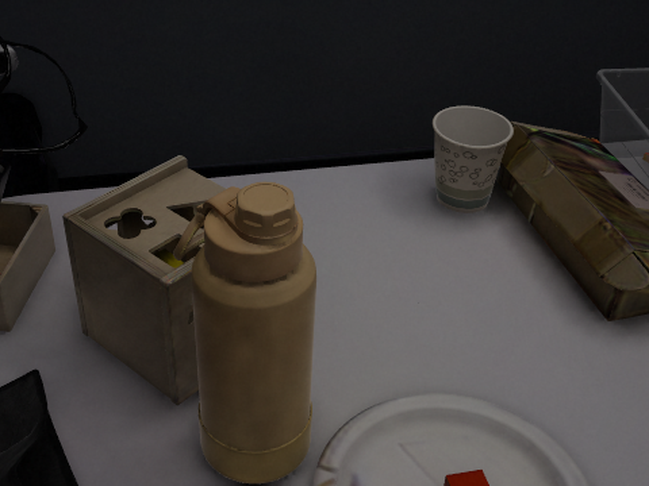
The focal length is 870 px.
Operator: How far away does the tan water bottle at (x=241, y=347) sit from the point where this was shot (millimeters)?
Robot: 614
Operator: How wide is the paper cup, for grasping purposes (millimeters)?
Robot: 74
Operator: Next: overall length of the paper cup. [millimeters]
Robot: 122
